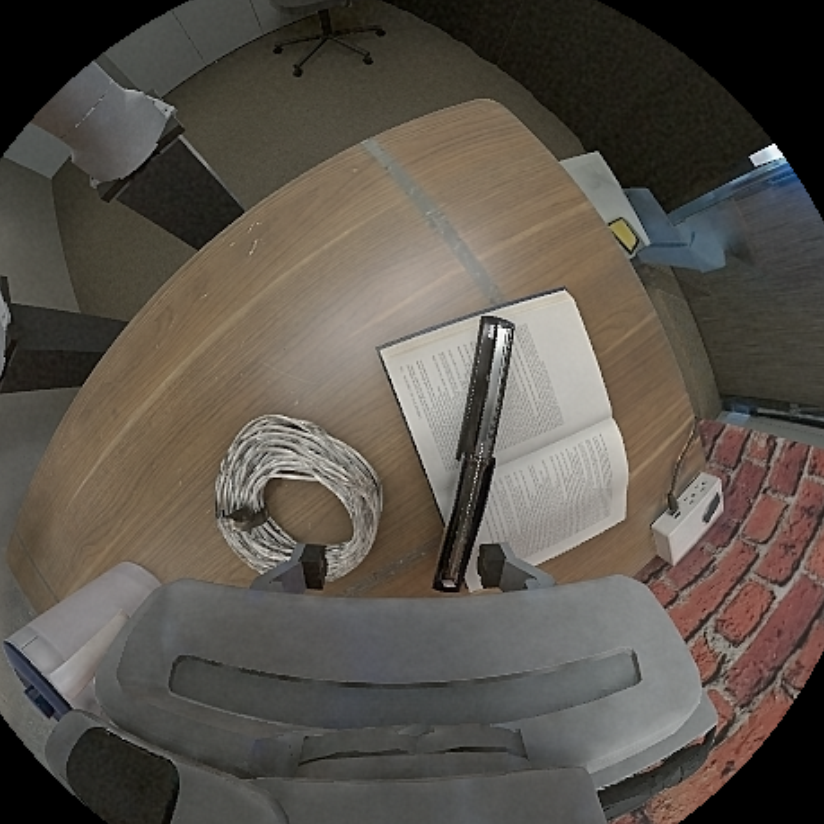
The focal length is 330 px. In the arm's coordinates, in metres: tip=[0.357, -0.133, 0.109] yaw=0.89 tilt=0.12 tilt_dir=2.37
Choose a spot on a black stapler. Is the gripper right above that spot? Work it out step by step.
Black stapler: pixel (478, 460)
Going straight down, the gripper lands at: (395, 462)
Offset right in the picture ≈ 0.078 m
Offset up in the picture ≈ 0.013 m
Picture right, in the arm's axes = (cos(yaw), sin(yaw)) = (cos(0.89), sin(0.89)) = (0.629, 0.777)
Picture up, in the arm's axes = (-sin(yaw), cos(yaw)) = (-0.777, 0.629)
Move = offset right · picture right + offset up · picture up = 0.078 · (0.629, 0.777) + 0.013 · (-0.777, 0.629) = (0.039, 0.069) m
Goal = tip + move = (0.357, -0.133) + (0.039, 0.069) = (0.396, -0.064) m
Length of the move = √(0.039² + 0.069²) = 0.079 m
Lined up (within 0.02 m)? 0.079 ≥ 0.02, so no
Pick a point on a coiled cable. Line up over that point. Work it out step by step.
Coiled cable: pixel (315, 460)
Going straight down, the gripper lands at: (395, 462)
Offset right in the picture ≈ -0.078 m
Offset up in the picture ≈ 0.012 m
Picture right, in the arm's axes = (cos(yaw), sin(yaw)) = (cos(0.89), sin(0.89)) = (0.629, 0.777)
Picture up, in the arm's axes = (-sin(yaw), cos(yaw)) = (-0.777, 0.629)
Move = offset right · picture right + offset up · picture up = -0.078 · (0.629, 0.777) + 0.012 · (-0.777, 0.629) = (-0.058, -0.053) m
Goal = tip + move = (0.357, -0.133) + (-0.058, -0.053) = (0.299, -0.186) m
Length of the move = √((-0.058)² + (-0.053)²) = 0.079 m
Lined up before moving (within 0.02 m)? 0.079 ≥ 0.02, so no
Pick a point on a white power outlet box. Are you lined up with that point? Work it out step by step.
White power outlet box: pixel (672, 537)
Going straight down, the gripper lands at: (395, 462)
Offset right in the picture ≈ 0.394 m
Offset up in the picture ≈ -0.111 m
Picture right, in the arm's axes = (cos(yaw), sin(yaw)) = (cos(0.89), sin(0.89)) = (0.629, 0.777)
Picture up, in the arm's axes = (-sin(yaw), cos(yaw)) = (-0.777, 0.629)
Move = offset right · picture right + offset up · picture up = 0.394 · (0.629, 0.777) + (-0.111) · (-0.777, 0.629) = (0.334, 0.236) m
Goal = tip + move = (0.357, -0.133) + (0.334, 0.236) = (0.691, 0.103) m
Length of the move = √(0.334² + 0.236²) = 0.409 m
Lined up (within 0.02 m)? 0.409 ≥ 0.02, so no
